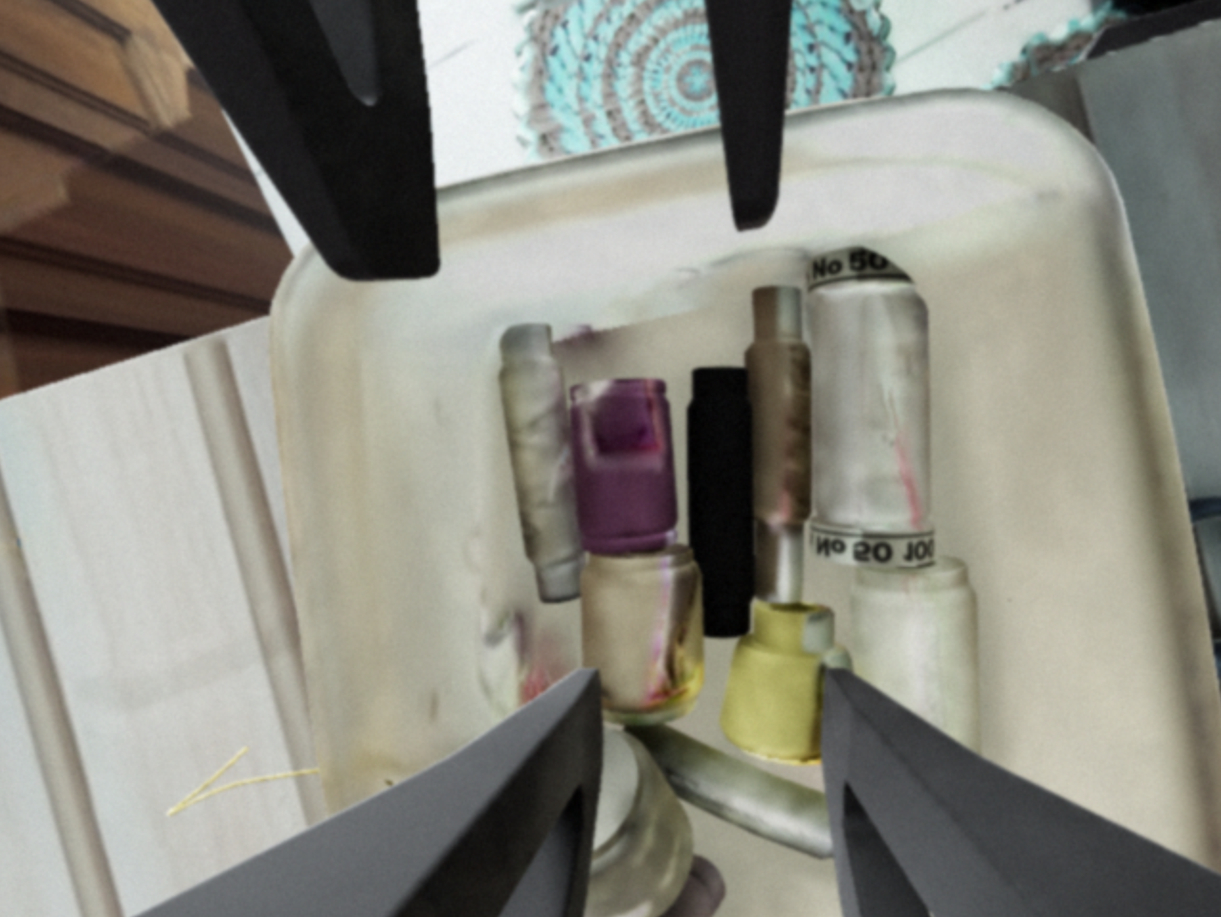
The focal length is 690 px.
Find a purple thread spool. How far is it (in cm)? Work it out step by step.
Location: (636, 485)
Opposite edges: (617, 379), (630, 553)
Apparent span = √((630 − 617)² + (553 − 379)²) = 174 px
Real span ≈ 2.9 cm
Depth = focal length × real span ÷ apparent span = 690 × 2.9 ÷ 174 = 11.5 cm
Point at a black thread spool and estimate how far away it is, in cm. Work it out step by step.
Location: (716, 399)
Opposite edges: (721, 366), (721, 638)
Apparent span = 638 − 366 = 272 px
Real span ≈ 4.7 cm
Depth = focal length × real span ÷ apparent span = 690 × 4.7 ÷ 272 = 11.9 cm
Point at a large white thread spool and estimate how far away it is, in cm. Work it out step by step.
Location: (892, 481)
Opposite edges: (868, 249), (873, 566)
Apparent span = √((873 − 868)² + (566 − 249)²) = 317 px
Real span ≈ 4.8 cm
Depth = focal length × real span ÷ apparent span = 690 × 4.8 ÷ 317 = 10.4 cm
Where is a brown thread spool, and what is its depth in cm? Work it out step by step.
Location: (785, 355)
Opposite edges: (777, 285), (777, 603)
Apparent span = 603 − 285 = 318 px
Real span ≈ 5.4 cm
Depth = focal length × real span ÷ apparent span = 690 × 5.4 ÷ 318 = 11.7 cm
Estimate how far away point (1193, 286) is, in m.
0.12
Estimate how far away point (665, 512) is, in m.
0.12
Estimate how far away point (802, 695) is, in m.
0.11
